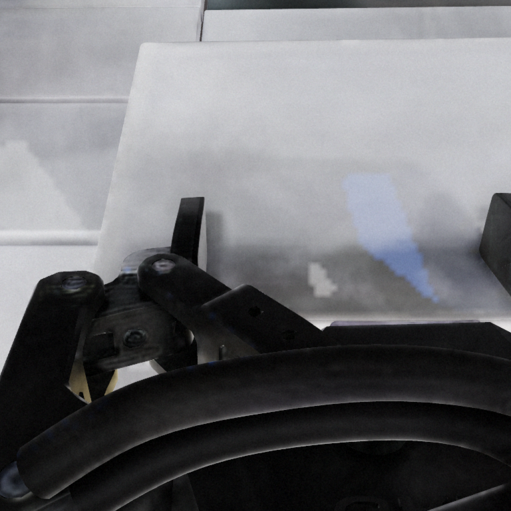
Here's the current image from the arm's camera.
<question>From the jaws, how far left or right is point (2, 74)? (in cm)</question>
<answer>Just about 23.5 cm left.</answer>
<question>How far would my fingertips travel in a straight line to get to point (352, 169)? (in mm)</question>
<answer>roughly 23 mm</answer>
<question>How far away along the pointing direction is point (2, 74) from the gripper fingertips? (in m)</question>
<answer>0.324 m ahead.</answer>
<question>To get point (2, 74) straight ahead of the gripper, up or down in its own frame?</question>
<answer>The gripper should go down.</answer>
